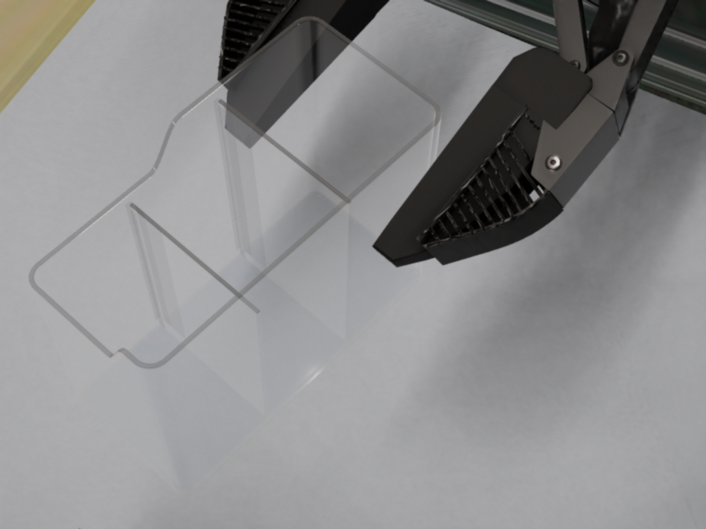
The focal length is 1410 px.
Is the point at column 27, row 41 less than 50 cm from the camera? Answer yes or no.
no
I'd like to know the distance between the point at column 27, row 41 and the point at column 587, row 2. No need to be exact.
27 cm
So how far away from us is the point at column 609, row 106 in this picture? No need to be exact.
44 cm
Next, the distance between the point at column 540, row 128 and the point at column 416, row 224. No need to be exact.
5 cm
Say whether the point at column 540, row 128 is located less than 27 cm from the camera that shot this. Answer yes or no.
no
